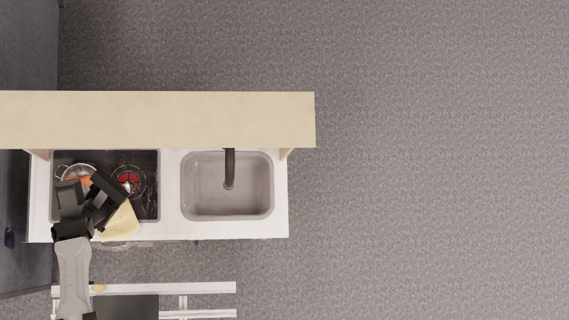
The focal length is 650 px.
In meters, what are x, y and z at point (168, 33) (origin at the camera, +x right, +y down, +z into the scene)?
(-0.431, -0.470, 2.382)

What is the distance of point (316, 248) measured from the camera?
7.669 feet

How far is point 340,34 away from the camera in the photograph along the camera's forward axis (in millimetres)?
2467

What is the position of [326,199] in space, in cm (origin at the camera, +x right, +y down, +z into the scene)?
(15.3, 14.3, 236.8)

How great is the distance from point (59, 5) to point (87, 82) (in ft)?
0.989

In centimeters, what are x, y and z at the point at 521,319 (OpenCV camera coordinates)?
(86.5, 58.4, 239.7)

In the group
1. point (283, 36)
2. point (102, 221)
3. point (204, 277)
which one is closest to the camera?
point (102, 221)

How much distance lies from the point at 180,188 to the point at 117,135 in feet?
1.462

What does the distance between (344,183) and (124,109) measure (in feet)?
4.157

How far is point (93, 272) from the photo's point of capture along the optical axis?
2.225m

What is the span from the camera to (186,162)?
168.6cm

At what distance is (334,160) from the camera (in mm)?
2393

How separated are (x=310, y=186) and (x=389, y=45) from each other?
0.626m

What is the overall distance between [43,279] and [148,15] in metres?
1.011

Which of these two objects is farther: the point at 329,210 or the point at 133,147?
the point at 329,210

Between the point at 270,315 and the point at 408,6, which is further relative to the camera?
the point at 408,6

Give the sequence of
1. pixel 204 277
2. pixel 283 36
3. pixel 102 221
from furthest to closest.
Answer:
pixel 283 36
pixel 204 277
pixel 102 221

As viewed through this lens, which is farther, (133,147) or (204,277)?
(204,277)

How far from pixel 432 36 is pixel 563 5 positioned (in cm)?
56.1

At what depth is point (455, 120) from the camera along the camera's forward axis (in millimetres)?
2476

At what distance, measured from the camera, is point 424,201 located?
7.922ft

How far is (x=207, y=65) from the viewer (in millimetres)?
2384

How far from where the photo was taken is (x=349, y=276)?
2.338 meters
